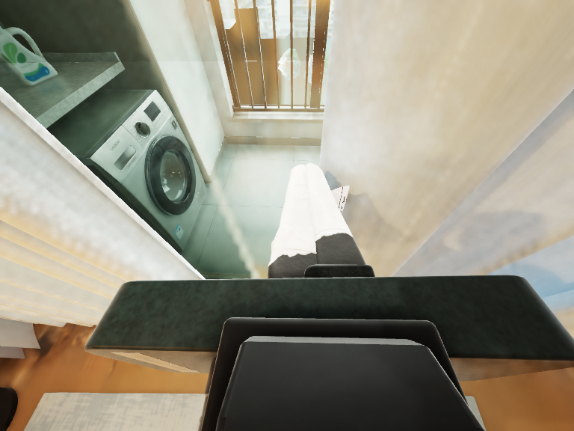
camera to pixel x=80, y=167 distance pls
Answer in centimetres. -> Pixel x=80, y=167 sits about 24.5 cm away.
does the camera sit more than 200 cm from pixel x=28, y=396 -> nope
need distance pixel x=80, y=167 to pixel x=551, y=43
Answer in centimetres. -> That's roughly 37.4 cm.
